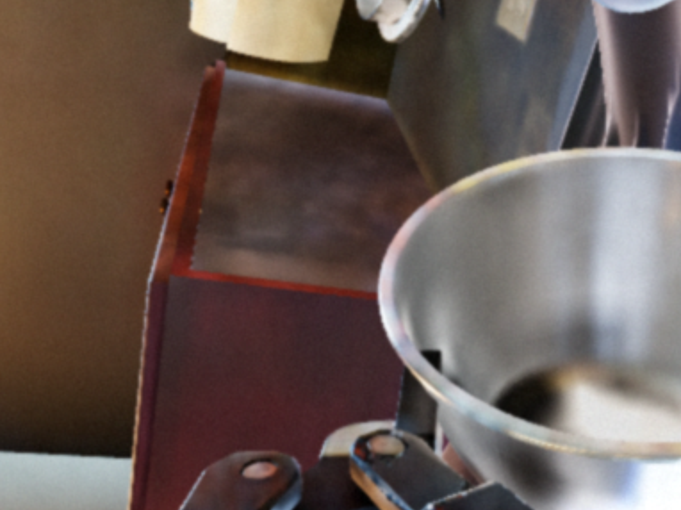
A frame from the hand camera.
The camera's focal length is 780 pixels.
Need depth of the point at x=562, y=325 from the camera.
The range from the camera to the point at x=562, y=325 is 18.9 centimetres.
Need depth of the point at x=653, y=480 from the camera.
The range from the camera to the point at x=653, y=480 is 11.2 centimetres.
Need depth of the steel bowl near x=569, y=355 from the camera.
The range from the camera to the steel bowl near x=569, y=355 is 19.1 centimetres.
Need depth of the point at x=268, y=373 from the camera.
The range from the camera to the point at x=268, y=373 is 84.2 centimetres.
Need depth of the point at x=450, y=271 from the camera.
The range from the camera to the point at x=450, y=271 is 17.3 centimetres.
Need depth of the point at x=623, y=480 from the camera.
The range from the camera to the point at x=623, y=480 is 11.3 centimetres.
